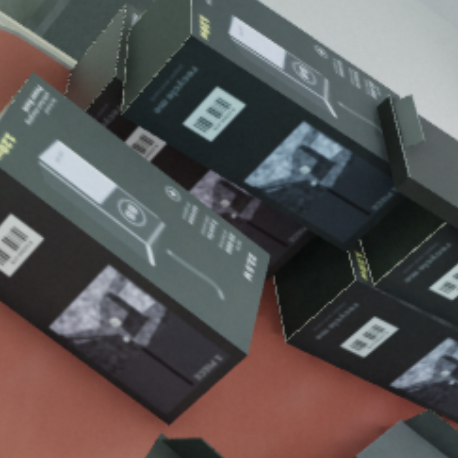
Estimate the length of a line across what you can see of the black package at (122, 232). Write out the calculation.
Real span ≈ 11.8 cm
Edges: (46, 335), (166, 175)
Span in the image = √((166 - 46)² + (335 - 175)²) = 200 px
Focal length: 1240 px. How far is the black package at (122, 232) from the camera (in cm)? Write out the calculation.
Depth = focal length · real span / span in the image = 1240 · 11.8 / 200 = 73.2 cm
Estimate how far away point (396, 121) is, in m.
0.776
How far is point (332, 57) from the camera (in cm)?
81.7
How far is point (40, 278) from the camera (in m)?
0.661
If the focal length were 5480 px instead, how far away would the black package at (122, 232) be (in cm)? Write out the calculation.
Depth = focal length · real span / span in the image = 5480 · 11.8 / 200 = 323.3 cm
